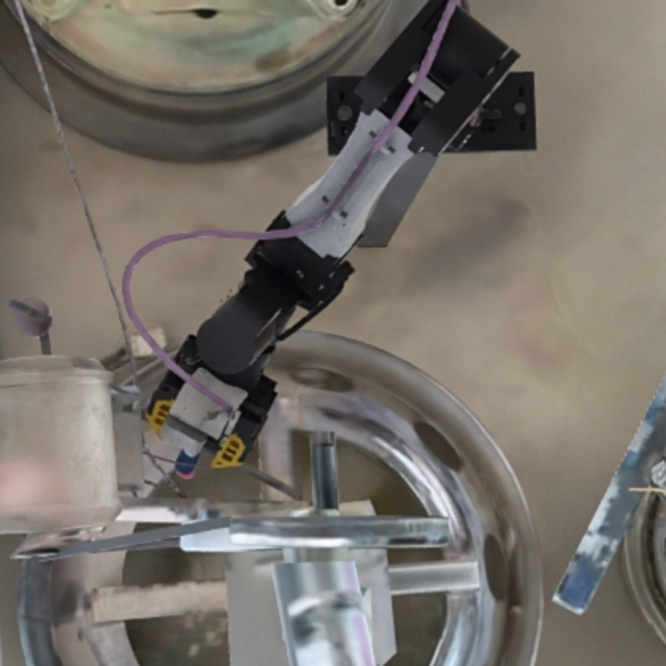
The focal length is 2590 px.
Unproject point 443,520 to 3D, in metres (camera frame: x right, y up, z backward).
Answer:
(0.097, -0.165, -2.279)

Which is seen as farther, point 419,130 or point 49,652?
point 49,652

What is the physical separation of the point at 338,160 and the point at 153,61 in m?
0.962

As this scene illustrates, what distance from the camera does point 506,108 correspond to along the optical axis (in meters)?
2.612

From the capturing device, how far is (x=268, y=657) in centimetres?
250.2

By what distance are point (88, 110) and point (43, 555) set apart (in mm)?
1169

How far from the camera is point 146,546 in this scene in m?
2.437

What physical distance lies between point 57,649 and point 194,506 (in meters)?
0.693

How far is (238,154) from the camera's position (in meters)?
3.457

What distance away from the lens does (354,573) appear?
2313 millimetres

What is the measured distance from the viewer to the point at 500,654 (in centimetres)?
317.0

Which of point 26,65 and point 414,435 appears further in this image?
point 26,65

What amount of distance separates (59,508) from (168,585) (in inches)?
27.78

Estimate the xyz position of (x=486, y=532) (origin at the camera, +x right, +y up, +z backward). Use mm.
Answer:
(186, -242, -3156)

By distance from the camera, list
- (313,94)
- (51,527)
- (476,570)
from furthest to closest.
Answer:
(313,94)
(476,570)
(51,527)

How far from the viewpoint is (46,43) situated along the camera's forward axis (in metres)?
3.225

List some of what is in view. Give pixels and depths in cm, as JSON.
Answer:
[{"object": "wheel rim machine stand", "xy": [46, 436], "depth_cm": 236.5}]

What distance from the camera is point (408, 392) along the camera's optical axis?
10.430ft
